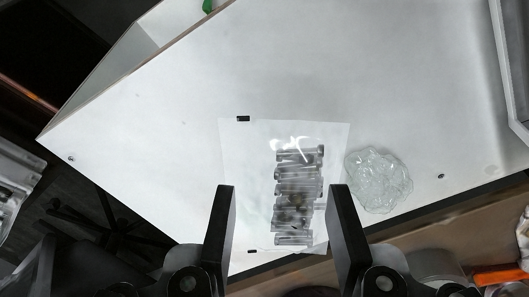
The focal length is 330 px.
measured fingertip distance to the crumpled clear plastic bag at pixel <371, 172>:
200 mm
